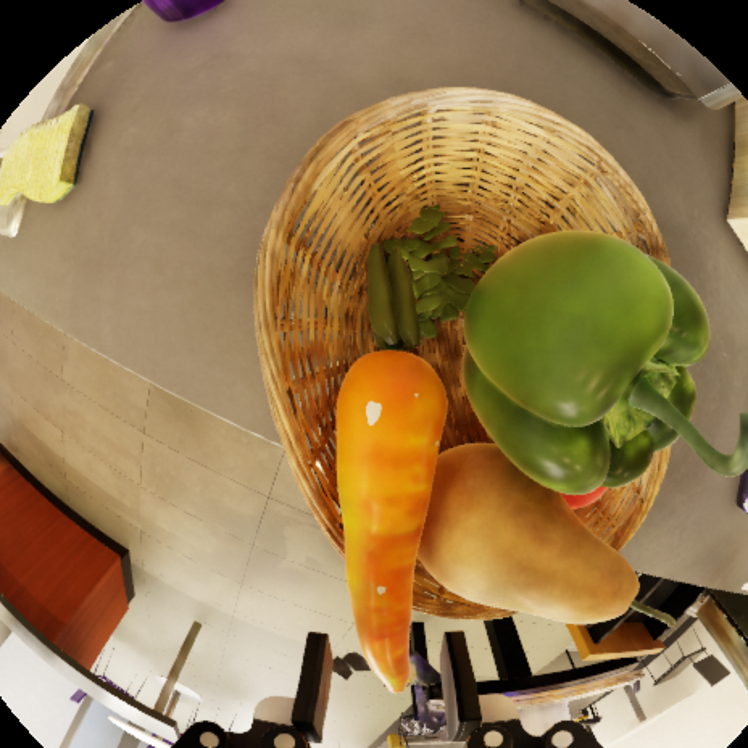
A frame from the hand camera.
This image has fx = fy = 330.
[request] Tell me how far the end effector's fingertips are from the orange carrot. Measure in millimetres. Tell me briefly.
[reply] 66 millimeters, roughly.
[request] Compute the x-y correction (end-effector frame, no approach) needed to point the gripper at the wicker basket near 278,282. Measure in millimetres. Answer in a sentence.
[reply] Move the gripper 34 millimeters to the left and 120 millimeters up.
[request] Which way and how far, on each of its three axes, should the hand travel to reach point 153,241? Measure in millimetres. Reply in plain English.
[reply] 128 millimeters to the left, 162 millimeters up and 81 millimeters forward, relative to the hand.
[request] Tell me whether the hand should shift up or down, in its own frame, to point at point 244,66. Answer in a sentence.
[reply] For pointing at point 244,66, the required vertical shift in the gripper's frame is up.
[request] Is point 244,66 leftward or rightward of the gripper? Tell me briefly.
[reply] Going by the photo, left.
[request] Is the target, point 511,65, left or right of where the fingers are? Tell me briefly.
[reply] Confirmed: right.
